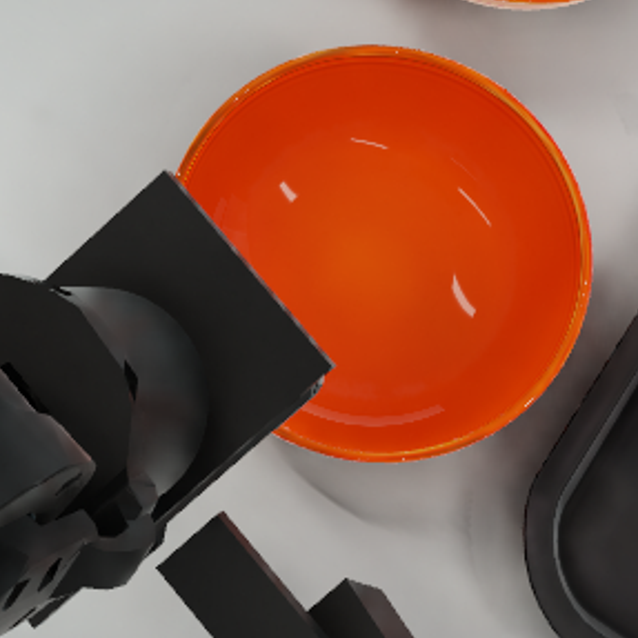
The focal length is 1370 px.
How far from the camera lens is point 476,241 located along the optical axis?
0.533 metres

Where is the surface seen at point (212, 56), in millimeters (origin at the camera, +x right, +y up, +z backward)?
(-43, 106, -557)

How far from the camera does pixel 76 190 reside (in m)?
0.541

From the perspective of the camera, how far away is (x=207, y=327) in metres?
0.344

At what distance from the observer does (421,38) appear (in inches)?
22.25

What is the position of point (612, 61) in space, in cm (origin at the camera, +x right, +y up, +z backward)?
(12.3, 10.8, -56.9)

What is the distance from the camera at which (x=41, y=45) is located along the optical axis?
55.3 centimetres

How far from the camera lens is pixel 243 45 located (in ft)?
1.834

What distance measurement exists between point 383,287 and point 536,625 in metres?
0.140

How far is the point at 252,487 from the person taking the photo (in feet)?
1.708

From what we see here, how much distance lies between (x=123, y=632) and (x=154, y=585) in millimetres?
20

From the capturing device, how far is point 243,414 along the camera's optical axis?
343mm

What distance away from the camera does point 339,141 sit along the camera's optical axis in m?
0.532

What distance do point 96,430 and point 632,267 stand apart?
32.2 centimetres

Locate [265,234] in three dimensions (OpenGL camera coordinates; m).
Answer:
(-0.020, 0.033, -0.529)
